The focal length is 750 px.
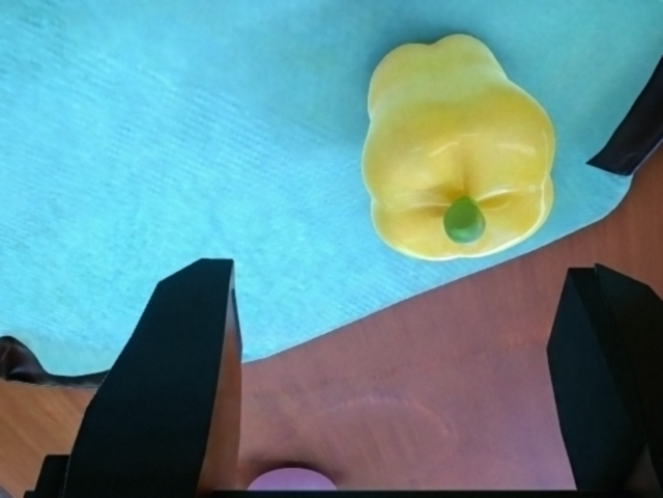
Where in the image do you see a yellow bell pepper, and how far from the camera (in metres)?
(434, 177), 0.171 metres

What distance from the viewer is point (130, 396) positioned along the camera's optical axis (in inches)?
3.72

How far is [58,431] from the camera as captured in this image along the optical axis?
0.322 meters

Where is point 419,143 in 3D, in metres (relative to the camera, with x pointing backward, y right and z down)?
(-0.166, 0.019, -0.023)

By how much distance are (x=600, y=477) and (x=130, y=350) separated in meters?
0.066

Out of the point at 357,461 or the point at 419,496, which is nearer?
the point at 419,496

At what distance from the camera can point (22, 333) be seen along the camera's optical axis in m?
0.278

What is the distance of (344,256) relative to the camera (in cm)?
25.7

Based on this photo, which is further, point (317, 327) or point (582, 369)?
point (317, 327)

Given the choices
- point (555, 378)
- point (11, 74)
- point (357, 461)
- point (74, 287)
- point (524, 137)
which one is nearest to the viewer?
point (555, 378)

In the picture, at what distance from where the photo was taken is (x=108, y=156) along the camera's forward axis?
22.8 centimetres

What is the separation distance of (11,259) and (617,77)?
0.201 m

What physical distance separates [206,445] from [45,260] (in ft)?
0.612

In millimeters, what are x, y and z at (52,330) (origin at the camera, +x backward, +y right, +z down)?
(-277, -103, 30)

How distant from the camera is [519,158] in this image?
16.9cm

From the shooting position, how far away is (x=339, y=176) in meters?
0.235

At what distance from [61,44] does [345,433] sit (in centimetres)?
20.0

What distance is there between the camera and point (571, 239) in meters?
0.257
